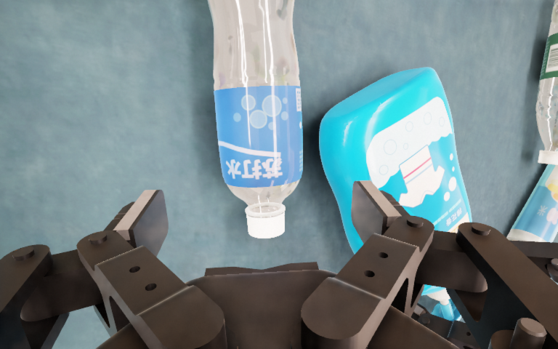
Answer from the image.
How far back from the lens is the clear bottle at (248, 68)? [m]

0.210m.

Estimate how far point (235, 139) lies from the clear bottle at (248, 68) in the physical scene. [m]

0.047m.

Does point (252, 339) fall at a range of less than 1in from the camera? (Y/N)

N.

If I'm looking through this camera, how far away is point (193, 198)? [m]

0.267m.

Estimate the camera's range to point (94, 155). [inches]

9.1in.

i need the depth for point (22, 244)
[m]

0.222m.

